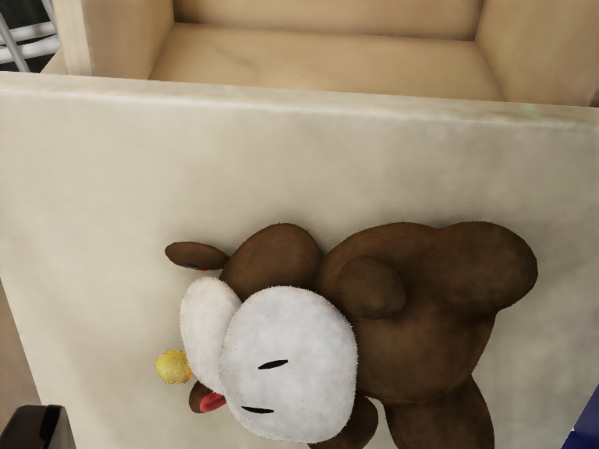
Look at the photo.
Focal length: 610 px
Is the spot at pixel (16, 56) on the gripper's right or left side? Left
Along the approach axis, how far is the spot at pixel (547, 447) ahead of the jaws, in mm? 51 millimetres
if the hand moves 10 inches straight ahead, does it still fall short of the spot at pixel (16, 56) No
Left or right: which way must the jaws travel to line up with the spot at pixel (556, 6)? Right
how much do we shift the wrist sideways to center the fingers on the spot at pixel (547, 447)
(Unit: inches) 2.6 inches right
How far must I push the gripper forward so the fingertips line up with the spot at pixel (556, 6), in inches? 2.8 inches
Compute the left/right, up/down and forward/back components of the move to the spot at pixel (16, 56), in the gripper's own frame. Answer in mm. 109 millimetres left, 31 millimetres up, 146 millimetres forward
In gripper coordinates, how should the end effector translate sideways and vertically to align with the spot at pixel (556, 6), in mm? 55 millimetres right, 57 millimetres up
